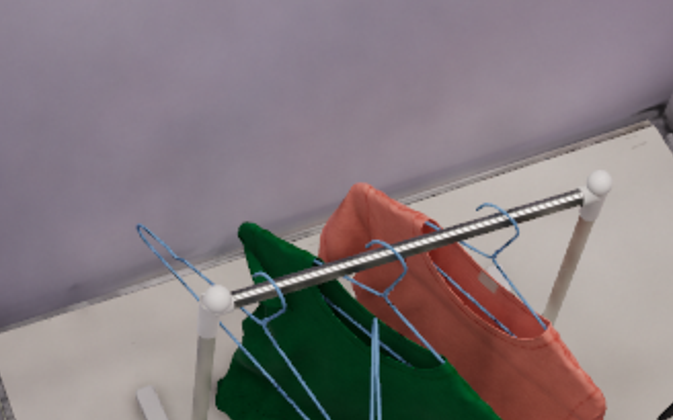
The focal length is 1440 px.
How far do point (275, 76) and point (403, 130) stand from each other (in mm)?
306

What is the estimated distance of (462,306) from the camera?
1.80 metres

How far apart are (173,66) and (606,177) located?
0.54m

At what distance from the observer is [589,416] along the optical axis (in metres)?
1.75

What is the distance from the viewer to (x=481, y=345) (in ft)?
6.04

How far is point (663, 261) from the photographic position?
222.0 centimetres

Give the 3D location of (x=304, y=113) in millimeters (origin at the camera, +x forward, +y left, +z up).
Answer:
(1968, 43, 132)

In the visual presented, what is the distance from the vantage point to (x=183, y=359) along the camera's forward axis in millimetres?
2068

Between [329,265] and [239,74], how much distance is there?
0.38m

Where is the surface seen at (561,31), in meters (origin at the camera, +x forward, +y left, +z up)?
(2.061, -0.322, 0.256)

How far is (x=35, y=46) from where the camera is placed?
64.15 inches

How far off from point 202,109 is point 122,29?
0.22 metres

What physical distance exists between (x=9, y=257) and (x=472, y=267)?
0.64m

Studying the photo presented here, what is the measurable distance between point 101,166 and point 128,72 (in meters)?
0.19

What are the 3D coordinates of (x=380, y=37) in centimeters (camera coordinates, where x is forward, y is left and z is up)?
(189.0, -5.8, 22.6)

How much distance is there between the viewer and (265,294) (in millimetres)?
1531

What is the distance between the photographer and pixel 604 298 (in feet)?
7.14

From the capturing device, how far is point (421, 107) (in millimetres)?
2079
